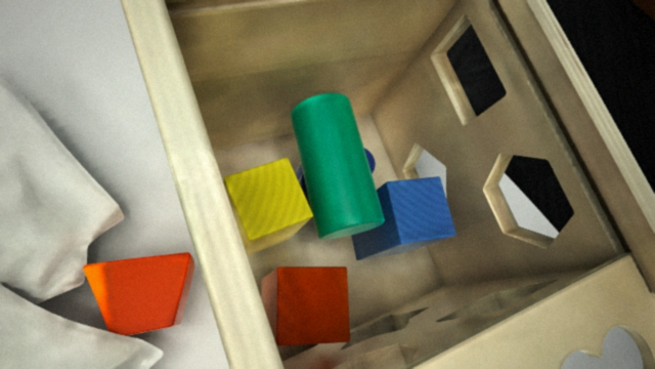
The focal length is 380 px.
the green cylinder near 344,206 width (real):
3 cm
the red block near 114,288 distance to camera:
16 cm
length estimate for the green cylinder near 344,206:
6 cm
